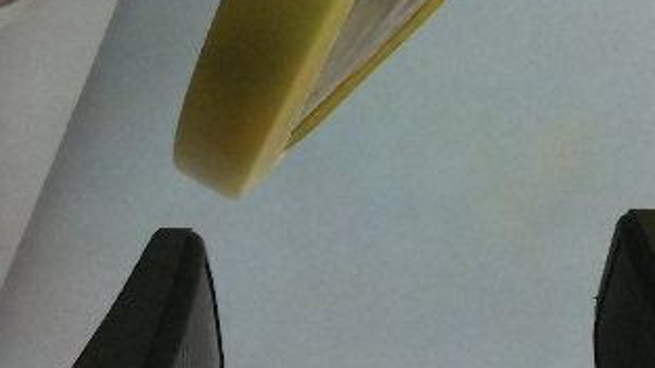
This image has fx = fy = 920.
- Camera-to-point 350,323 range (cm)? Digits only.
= 46.9
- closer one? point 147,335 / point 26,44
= point 147,335
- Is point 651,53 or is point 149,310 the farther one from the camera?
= point 651,53
